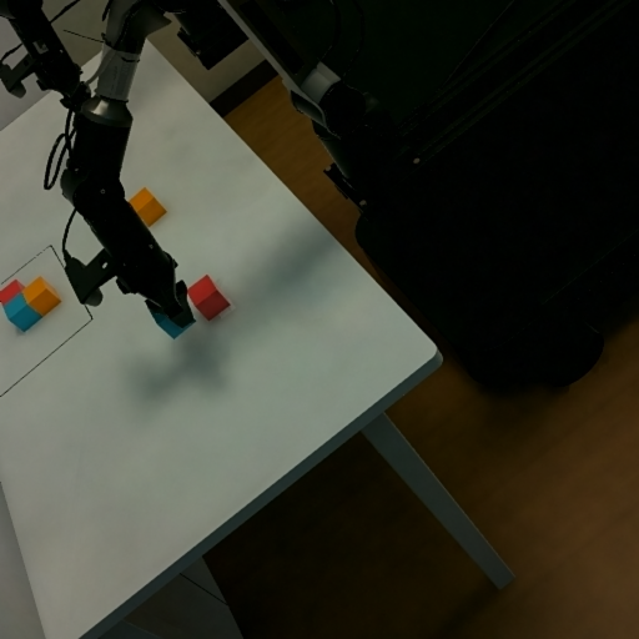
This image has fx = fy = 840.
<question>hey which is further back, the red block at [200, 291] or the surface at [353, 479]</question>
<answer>the surface at [353, 479]</answer>
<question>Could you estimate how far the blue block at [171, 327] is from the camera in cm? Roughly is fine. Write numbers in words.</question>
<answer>one hundred twelve centimetres</answer>
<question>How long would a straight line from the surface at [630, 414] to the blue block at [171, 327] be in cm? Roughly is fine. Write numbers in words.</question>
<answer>ninety-nine centimetres</answer>
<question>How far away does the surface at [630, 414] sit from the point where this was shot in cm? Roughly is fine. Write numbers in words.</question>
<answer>one hundred sixty-six centimetres</answer>
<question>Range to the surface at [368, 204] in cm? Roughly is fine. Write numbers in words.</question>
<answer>one hundred sixteen centimetres</answer>
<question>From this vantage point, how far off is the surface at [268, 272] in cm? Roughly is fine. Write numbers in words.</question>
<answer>one hundred twenty-two centimetres</answer>
